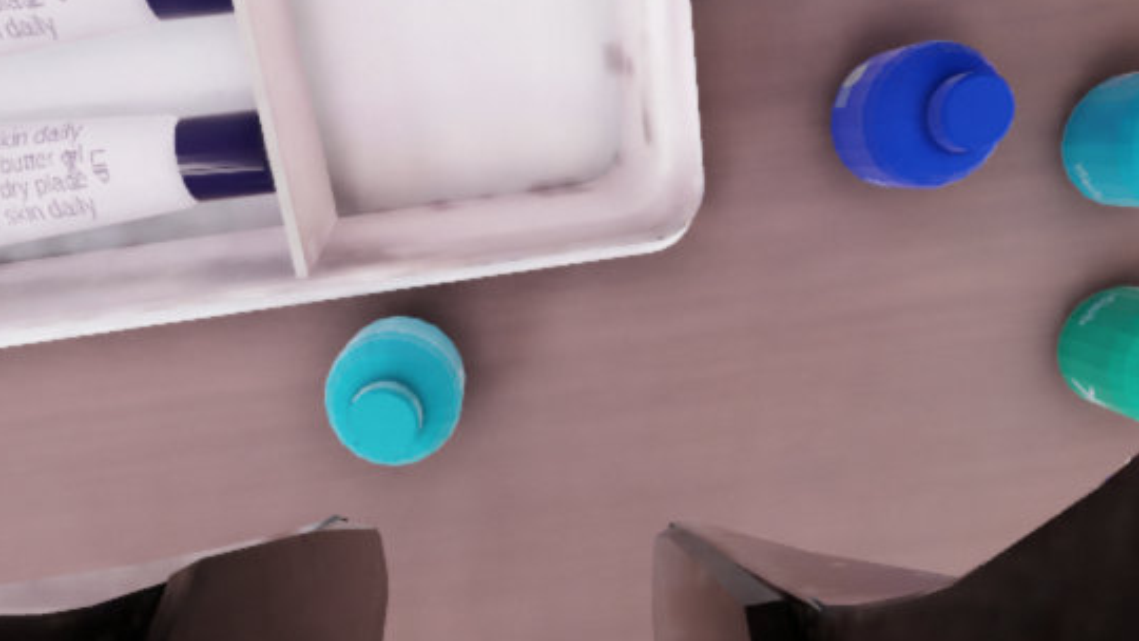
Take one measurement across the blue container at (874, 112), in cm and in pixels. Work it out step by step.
True size ≈ 2.5 cm
Opposite edges: (912, 187), (916, 44)
Size in pixels = √((916 − 912)² + (187 − 44)²) = 143 px
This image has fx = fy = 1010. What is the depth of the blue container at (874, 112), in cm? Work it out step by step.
Distance from the camera = focal length × true size / size in pixels = 1010 × 2.5 / 143 = 17.7 cm
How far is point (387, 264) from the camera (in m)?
0.173
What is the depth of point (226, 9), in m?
0.178
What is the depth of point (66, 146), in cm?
18.2
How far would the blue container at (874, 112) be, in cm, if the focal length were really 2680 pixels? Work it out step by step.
Distance from the camera = focal length × true size / size in pixels = 2680 × 2.5 / 143 = 46.9 cm
